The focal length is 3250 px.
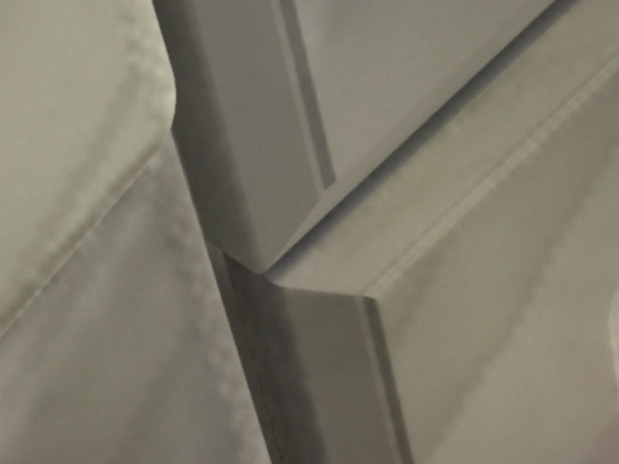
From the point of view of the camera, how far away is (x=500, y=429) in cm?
53.0

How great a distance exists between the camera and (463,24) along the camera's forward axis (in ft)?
1.511

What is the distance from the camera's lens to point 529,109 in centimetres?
48.9

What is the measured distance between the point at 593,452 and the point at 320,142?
0.432ft

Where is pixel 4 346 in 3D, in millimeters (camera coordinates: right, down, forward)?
(-37, 14, 399)

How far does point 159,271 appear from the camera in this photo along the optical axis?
0.415m

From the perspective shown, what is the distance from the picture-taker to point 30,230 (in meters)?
0.385

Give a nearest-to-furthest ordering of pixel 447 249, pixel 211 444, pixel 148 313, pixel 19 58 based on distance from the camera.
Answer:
pixel 19 58 < pixel 148 313 < pixel 211 444 < pixel 447 249

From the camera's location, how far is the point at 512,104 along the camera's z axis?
487 millimetres

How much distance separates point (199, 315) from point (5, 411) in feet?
0.110

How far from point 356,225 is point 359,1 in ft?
0.153

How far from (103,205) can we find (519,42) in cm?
11.3

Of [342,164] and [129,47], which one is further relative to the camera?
[342,164]

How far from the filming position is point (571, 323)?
530mm

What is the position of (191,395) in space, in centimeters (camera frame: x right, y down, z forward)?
(-1.6, 2.2, 43.5)

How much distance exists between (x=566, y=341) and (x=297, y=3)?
0.124m

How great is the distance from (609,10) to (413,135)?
0.039 meters

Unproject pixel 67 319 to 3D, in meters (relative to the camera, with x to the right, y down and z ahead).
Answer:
(-0.030, 0.011, 0.406)

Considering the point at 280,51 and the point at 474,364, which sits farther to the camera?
the point at 474,364

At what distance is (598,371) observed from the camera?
546mm

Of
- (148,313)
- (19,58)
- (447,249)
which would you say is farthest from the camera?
(447,249)

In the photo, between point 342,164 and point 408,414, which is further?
point 408,414

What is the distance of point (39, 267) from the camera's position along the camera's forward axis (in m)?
0.390
